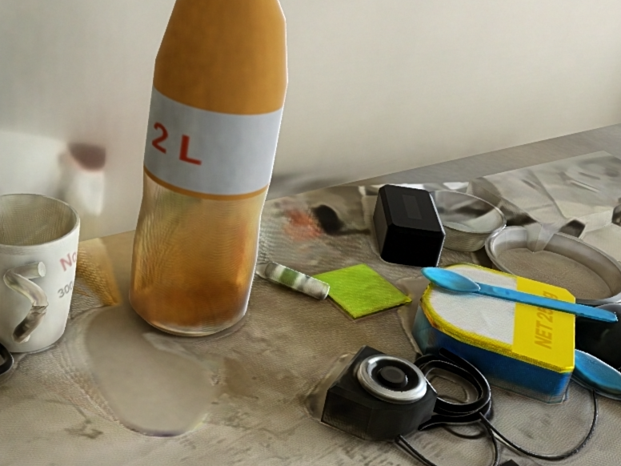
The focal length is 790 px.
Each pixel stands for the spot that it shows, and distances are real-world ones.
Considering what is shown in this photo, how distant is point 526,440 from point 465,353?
3.49 inches

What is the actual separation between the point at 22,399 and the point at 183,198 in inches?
7.34

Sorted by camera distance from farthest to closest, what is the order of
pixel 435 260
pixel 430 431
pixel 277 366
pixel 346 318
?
pixel 435 260
pixel 346 318
pixel 277 366
pixel 430 431

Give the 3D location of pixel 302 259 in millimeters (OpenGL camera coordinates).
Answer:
(-9, -27, -830)

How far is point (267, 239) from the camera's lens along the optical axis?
0.85m

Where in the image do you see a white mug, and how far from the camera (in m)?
(29,262), 0.579 m

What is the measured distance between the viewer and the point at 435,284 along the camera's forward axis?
2.460ft

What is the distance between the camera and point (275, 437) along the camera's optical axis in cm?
59.2

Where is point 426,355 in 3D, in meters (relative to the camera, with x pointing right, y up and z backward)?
(0.102, -0.108, -0.700)

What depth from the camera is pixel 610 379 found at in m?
0.70

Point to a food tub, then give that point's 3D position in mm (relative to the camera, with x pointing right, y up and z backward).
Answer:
(513, 328), at (180, -85, -703)

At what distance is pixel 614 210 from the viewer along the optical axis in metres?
1.00

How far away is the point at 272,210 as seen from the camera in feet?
3.01

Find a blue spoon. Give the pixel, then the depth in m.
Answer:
(459, 286), 0.739 m

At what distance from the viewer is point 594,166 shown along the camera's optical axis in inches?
43.74

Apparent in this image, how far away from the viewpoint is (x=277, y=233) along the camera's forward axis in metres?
0.87

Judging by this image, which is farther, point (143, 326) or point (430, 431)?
point (143, 326)

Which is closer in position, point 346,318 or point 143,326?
point 143,326

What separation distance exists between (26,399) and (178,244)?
15.7 centimetres

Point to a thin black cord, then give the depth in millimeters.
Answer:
[488,423], 631 millimeters

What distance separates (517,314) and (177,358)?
0.31m
